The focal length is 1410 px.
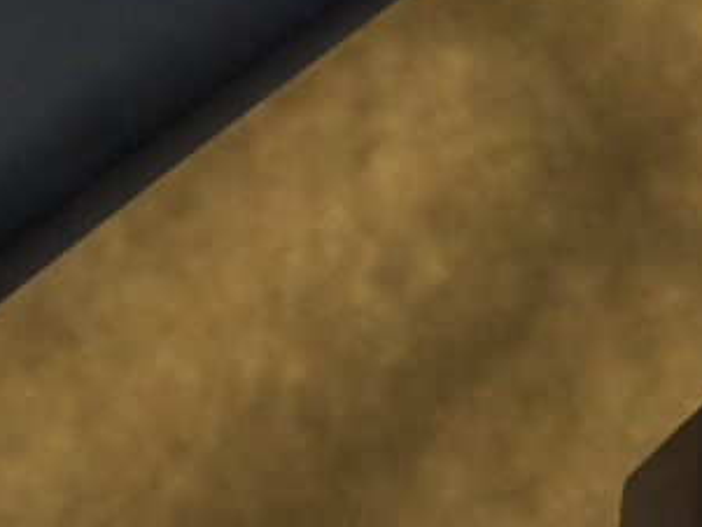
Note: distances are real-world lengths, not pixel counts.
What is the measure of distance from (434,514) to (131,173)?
15.8cm

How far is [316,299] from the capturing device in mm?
294

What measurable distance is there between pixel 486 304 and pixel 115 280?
7.8 cm

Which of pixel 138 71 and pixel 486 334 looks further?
pixel 486 334

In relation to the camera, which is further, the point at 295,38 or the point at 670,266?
the point at 670,266

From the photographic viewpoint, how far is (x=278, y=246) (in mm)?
296

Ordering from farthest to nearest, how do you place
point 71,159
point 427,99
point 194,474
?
point 427,99, point 194,474, point 71,159

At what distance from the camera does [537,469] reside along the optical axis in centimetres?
28.5

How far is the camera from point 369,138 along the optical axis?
302mm

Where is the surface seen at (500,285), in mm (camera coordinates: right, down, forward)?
(31, 5, 294)

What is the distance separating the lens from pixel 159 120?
0.137 m

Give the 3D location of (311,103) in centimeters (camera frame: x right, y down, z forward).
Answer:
(-0.9, -3.5, 30.4)

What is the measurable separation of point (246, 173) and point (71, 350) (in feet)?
0.172

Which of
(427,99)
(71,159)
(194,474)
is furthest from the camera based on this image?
(427,99)

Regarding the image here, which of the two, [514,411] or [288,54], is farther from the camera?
[514,411]

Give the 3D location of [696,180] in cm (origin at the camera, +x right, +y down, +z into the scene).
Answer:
(7.3, -1.8, 30.0)

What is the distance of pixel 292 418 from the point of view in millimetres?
287

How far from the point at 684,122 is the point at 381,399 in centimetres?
8.9

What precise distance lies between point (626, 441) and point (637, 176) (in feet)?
0.186

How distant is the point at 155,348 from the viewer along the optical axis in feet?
0.955

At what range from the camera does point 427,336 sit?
0.956ft

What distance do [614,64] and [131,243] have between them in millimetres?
111

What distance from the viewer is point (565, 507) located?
0.283m
